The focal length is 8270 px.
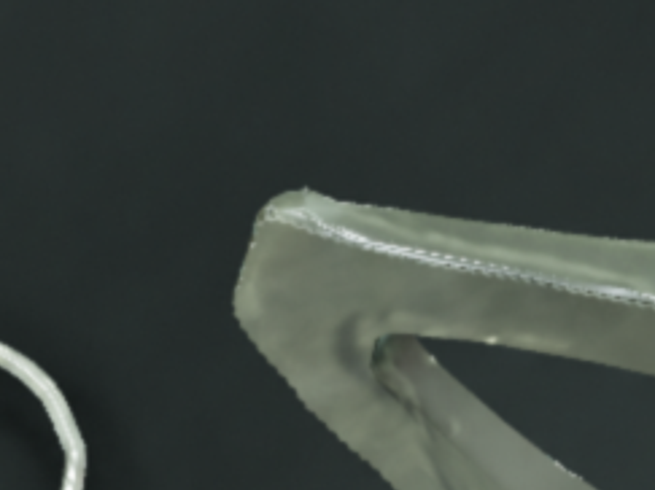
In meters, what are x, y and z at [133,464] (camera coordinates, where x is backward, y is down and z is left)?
(-1.289, 0.034, 0.030)

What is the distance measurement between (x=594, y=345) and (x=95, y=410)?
0.599 m

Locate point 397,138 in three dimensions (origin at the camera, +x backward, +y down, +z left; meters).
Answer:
(-1.310, -0.017, -0.011)

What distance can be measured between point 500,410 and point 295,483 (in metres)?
0.034

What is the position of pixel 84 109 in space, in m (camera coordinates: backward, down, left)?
(-1.318, -0.022, 0.039)

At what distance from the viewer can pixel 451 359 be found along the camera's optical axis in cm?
129.2

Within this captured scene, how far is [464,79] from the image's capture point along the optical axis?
131.4 centimetres

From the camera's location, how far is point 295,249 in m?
0.707

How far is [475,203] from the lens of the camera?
1.304 m

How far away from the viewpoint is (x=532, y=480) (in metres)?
0.715

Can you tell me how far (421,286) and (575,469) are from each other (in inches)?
22.87

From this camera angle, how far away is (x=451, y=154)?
1308 mm

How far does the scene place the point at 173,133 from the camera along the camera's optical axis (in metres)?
1.314

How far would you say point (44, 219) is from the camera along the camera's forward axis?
1.309 m

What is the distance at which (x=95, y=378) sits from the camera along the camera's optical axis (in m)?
1.296
